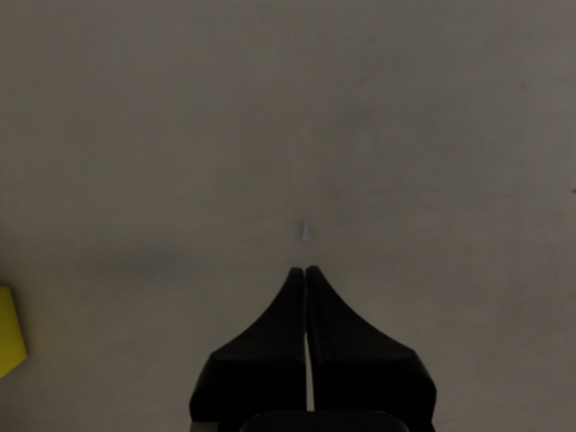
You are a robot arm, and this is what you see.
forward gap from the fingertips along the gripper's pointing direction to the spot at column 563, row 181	0.046 m
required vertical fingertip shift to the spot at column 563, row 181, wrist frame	0.040 m up
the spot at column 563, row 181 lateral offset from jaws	0.147 m to the right
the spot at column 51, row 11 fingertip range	0.197 m
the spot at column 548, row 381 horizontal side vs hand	right
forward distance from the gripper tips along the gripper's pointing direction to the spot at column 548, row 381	0.031 m
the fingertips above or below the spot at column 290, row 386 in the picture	above
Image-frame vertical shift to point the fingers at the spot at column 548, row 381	down
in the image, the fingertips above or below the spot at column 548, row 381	above
